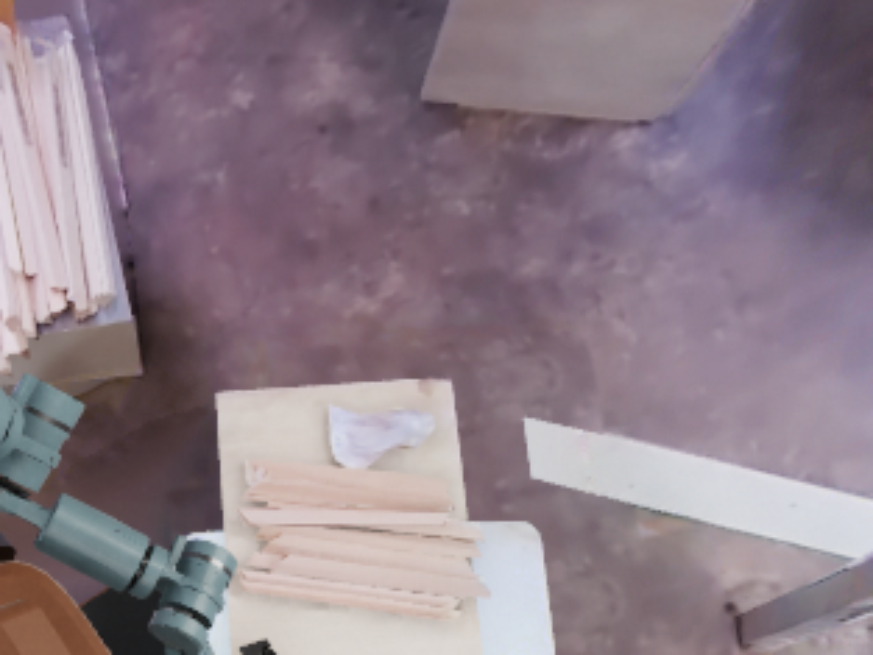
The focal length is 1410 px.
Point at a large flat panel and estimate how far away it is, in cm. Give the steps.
Pixel: (642, 37)
Opposite edges: (444, 14), (714, 47)
Span in the image = sqrt((714 - 444)^2 + (47 - 14)^2) = 272 px
True span ≈ 46.4 cm
Distance = focal length * true span / span in the image = 1410 * 46.4 / 272 = 240.5 cm
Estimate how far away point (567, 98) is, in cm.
258.5
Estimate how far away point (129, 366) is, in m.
2.386
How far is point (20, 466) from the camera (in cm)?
145.4
